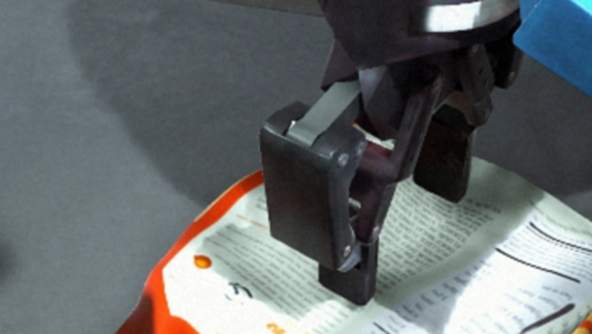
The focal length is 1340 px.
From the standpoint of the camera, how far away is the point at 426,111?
0.446 meters

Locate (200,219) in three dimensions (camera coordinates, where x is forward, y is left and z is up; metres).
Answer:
(0.533, 0.038, -0.021)

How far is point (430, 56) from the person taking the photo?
446mm

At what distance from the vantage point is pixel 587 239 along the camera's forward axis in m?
0.531

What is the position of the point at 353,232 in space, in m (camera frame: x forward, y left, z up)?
(0.449, -0.019, -0.022)

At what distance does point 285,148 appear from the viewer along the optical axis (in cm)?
41.4

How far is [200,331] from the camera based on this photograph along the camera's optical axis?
49.5 cm

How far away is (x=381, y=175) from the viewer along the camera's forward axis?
453mm

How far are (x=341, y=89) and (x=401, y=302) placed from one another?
11.2 centimetres

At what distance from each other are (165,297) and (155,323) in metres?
0.011

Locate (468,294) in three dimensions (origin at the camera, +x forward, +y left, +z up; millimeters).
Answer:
(509, -65, -48)

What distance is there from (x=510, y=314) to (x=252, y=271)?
3.83 inches

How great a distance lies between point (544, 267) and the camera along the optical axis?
0.519m

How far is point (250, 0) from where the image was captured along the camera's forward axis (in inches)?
82.02

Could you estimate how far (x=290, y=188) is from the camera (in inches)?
16.84

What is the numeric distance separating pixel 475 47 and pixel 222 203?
0.432 ft
